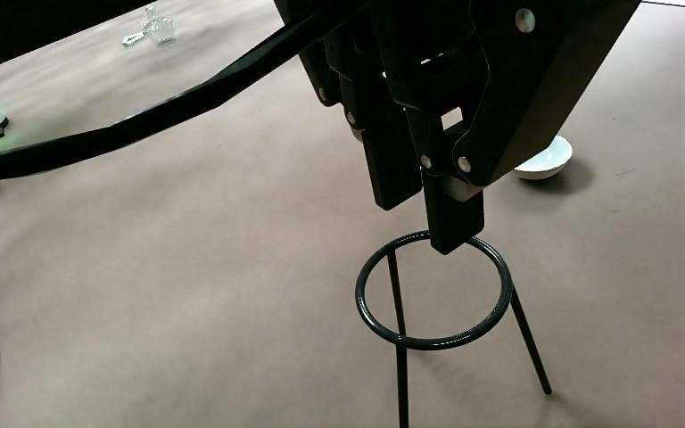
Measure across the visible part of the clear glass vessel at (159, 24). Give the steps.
Real size ≈ 7.1 cm
Edge pixels: (146, 36), (168, 17)
Apparent size = sqrt((168 - 146)^2 + (36 - 17)^2) = 29 px
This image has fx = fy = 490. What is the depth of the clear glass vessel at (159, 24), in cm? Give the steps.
Distance = focal length * real size / apparent size = 490 * 7.1 / 29 = 120.0 cm
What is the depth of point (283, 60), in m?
0.099
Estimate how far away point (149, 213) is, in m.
0.634
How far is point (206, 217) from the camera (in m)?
0.594
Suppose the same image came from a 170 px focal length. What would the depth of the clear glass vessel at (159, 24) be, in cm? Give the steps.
Distance = focal length * real size / apparent size = 170 * 7.1 / 29 = 41.6 cm
